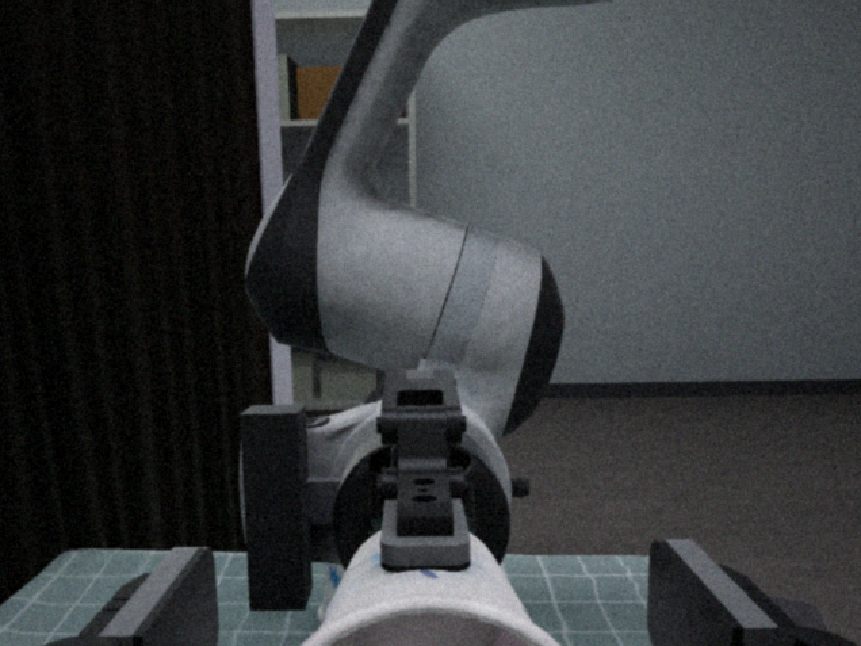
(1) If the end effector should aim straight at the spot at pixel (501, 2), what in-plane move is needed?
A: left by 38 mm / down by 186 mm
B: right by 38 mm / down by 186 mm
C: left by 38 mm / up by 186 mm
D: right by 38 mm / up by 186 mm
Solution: D: right by 38 mm / up by 186 mm
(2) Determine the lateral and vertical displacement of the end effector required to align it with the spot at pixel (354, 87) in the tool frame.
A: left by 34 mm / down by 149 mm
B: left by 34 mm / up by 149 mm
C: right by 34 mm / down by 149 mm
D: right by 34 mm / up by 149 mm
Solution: B: left by 34 mm / up by 149 mm
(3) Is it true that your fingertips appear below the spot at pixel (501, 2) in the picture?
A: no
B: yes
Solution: B: yes
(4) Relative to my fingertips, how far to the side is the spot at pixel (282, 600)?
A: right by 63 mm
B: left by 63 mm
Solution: B: left by 63 mm
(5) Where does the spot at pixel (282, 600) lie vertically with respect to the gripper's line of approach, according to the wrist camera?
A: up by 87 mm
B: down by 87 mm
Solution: B: down by 87 mm
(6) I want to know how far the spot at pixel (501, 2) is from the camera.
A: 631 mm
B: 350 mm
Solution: B: 350 mm
